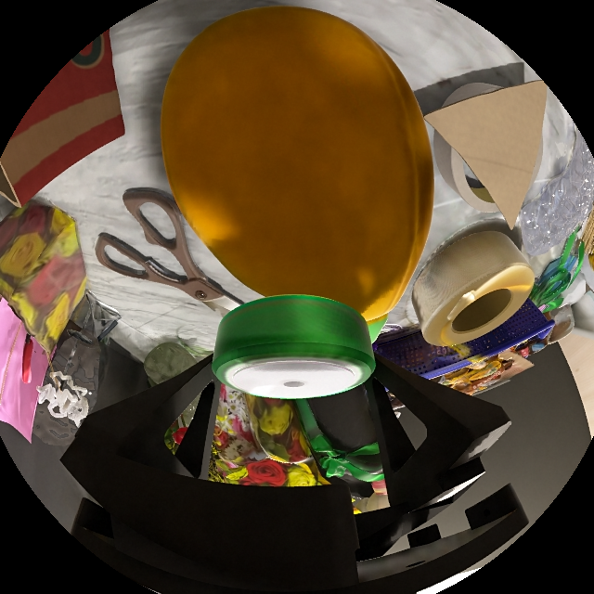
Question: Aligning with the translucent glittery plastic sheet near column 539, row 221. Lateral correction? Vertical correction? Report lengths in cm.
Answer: right 24.1 centimeters, up 9.6 centimeters

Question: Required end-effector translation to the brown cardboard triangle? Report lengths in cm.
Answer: right 11.4 centimeters, up 13.7 centimeters, forward 1.1 centimeters

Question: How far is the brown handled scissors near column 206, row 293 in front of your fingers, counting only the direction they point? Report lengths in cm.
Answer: 10.4 centimeters

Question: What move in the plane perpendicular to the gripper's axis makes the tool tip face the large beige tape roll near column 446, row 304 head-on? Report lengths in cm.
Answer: right 13.3 centimeters, up 0.3 centimeters

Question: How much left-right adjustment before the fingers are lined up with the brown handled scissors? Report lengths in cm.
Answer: left 8.3 centimeters

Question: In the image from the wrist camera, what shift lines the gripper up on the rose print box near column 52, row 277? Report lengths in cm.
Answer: left 22.4 centimeters, up 4.4 centimeters

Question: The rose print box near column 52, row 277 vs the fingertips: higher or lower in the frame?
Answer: higher

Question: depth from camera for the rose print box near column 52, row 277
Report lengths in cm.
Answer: 12.0 centimeters

